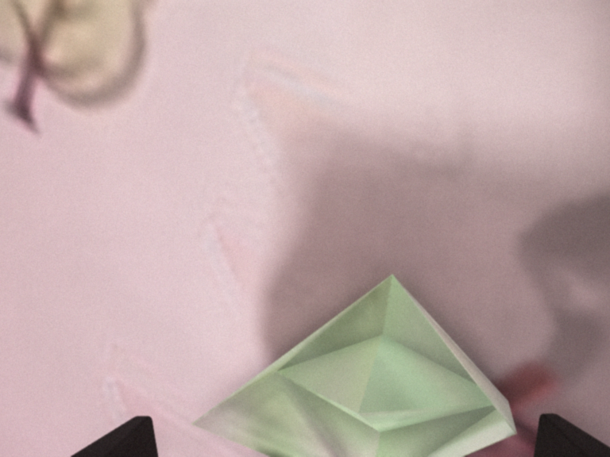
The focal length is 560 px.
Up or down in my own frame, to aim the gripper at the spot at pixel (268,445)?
down

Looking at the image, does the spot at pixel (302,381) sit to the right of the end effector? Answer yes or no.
no

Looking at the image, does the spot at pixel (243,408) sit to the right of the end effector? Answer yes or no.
no

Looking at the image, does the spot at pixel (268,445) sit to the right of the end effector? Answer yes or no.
no

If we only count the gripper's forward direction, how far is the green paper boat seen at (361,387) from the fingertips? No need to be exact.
about 1 centimeter

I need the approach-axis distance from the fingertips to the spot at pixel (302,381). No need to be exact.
about 2 centimeters

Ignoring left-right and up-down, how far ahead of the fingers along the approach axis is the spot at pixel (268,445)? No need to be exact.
about 1 centimeter

